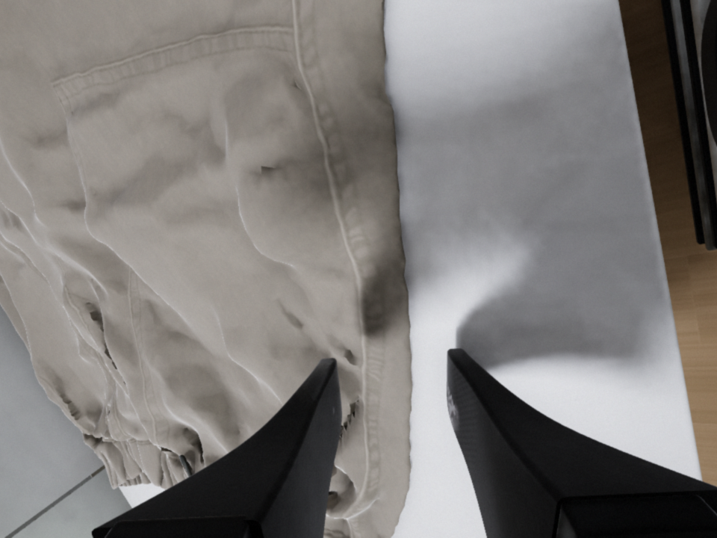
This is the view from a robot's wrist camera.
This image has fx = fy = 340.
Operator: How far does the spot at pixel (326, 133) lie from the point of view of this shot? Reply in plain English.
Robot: Looks like 103 millimeters.
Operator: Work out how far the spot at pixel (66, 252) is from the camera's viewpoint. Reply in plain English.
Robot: About 221 millimeters from the camera.
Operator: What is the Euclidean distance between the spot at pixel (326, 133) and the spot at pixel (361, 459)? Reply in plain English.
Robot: Estimated: 139 millimeters.
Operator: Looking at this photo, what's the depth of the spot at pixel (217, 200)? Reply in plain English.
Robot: That's 137 millimeters.
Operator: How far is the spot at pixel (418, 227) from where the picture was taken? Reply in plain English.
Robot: I'd say 112 millimeters.
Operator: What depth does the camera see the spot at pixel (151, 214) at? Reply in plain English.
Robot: About 149 millimeters from the camera.
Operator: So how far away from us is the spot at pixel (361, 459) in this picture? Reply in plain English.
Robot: Maybe 155 millimeters.
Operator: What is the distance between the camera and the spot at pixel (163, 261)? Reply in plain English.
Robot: Roughly 161 millimeters from the viewpoint.
